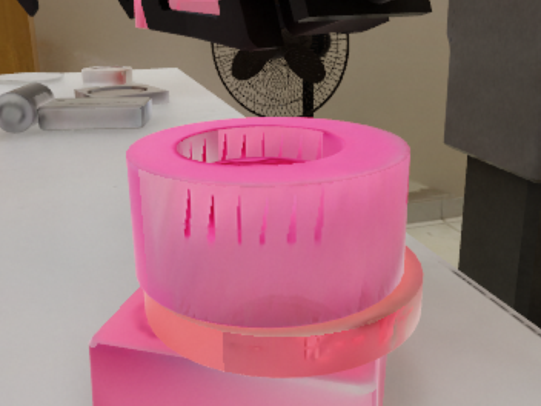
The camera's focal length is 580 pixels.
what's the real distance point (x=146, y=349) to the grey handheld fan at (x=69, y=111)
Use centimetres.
38.1 cm
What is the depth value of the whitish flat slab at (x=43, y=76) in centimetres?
79.4 cm
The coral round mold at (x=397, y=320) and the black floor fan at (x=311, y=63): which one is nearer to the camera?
the coral round mold
